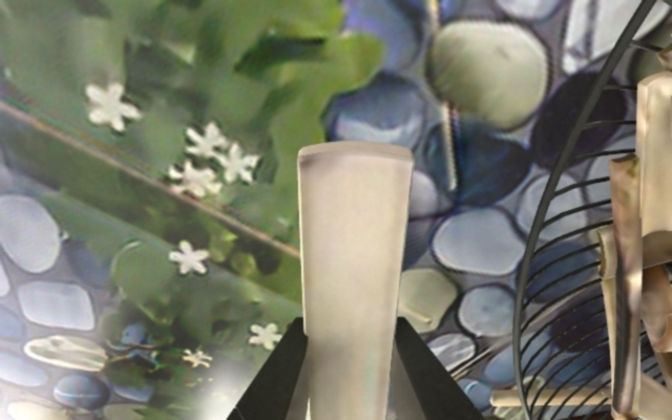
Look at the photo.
Operator: Not the pixel distance, the real one: how far is the spot at pixel (x=308, y=382) from the spot at pixel (x=528, y=258)?
(A) 13 cm
(B) 9 cm
(C) 6 cm
Robot: (B) 9 cm
Operator: What's the distance between the spot at pixel (x=342, y=318) and the black wire basket @ (x=546, y=197)?
(A) 14 cm
(B) 8 cm
Robot: (B) 8 cm
Operator: Calculate the distance from the spot at pixel (x=347, y=307) to the spot at pixel (x=593, y=154).
(A) 11 cm
(B) 6 cm
Robot: (A) 11 cm
Operator: What's the depth to the spot at pixel (x=593, y=154)?
(A) 3 cm
(B) 8 cm
(C) 5 cm
(D) 15 cm
Robot: (D) 15 cm
Operator: What depth would a depth sensor at the camera report for the black wire basket @ (x=546, y=197)?
(A) 13 cm
(B) 2 cm
(C) 4 cm
(D) 8 cm
Robot: (A) 13 cm
